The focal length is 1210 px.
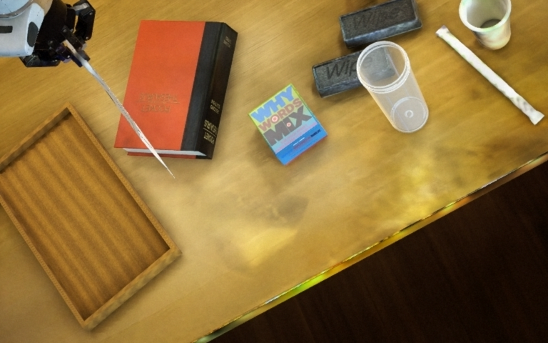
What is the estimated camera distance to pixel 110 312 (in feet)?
6.49

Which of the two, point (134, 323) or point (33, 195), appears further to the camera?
point (33, 195)

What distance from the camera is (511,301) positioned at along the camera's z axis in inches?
99.76

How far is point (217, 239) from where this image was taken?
1966 millimetres

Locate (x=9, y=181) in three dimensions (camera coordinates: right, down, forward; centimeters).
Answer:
(-46.4, 1.8, 211.9)

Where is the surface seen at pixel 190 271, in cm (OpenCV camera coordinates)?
(-13.6, 16.2, 196.2)

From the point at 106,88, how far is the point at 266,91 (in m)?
0.32

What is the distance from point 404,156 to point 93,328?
580 millimetres

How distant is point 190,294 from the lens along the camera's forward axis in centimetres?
194.9

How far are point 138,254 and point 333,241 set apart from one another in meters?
0.33

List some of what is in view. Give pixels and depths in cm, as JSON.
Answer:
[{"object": "dark grey bar", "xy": [380, 18], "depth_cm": 197.9}, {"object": "white paper", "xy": [132, 123], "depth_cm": 178.4}, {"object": "clear plastic container", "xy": [377, 75], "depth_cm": 184.5}, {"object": "wooden tray wall", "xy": [140, 279], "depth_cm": 195.7}]

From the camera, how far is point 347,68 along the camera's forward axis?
6.455ft

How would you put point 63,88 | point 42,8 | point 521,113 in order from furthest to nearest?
1. point 63,88
2. point 521,113
3. point 42,8

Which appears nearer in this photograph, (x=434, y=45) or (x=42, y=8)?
(x=42, y=8)

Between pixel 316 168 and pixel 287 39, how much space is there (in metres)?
0.24

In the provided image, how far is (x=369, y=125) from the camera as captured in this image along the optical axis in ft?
6.40

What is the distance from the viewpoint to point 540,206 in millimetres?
2583

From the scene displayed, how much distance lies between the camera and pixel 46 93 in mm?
2167
